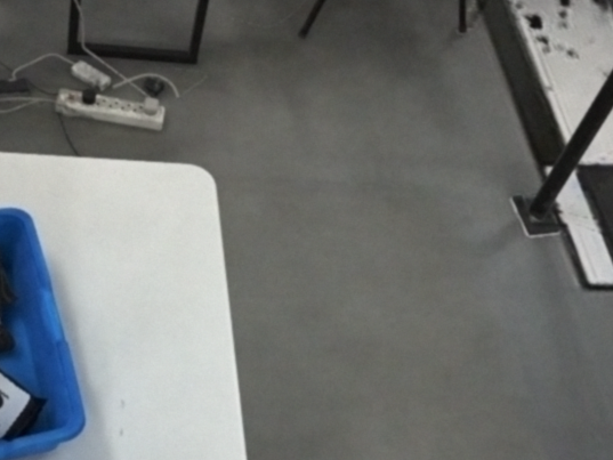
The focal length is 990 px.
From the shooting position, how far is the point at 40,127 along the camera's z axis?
2443mm

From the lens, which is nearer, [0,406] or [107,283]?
[0,406]

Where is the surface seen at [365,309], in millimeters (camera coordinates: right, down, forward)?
(140, 188, 2318)

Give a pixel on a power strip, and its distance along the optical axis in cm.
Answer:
(153, 112), 249.4 cm

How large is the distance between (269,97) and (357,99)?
0.840ft

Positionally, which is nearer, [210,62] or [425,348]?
[425,348]

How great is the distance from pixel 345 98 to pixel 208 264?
152.5 centimetres

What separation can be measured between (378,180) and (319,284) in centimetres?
40.4

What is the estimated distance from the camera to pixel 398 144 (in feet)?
8.886

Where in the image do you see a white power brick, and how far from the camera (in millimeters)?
(95, 77), 2560 millimeters

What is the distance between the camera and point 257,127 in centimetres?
262.0

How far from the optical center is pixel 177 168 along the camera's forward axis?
1424 millimetres

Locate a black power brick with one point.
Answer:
(9,88)

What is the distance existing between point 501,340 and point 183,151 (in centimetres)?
91.7

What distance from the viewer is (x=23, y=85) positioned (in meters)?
2.479

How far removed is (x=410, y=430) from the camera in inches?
84.02

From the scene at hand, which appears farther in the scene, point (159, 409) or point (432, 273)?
point (432, 273)

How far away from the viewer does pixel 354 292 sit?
234.2 centimetres

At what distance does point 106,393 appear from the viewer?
116.9cm

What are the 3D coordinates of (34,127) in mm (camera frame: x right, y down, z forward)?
(-658, -248, 2439)
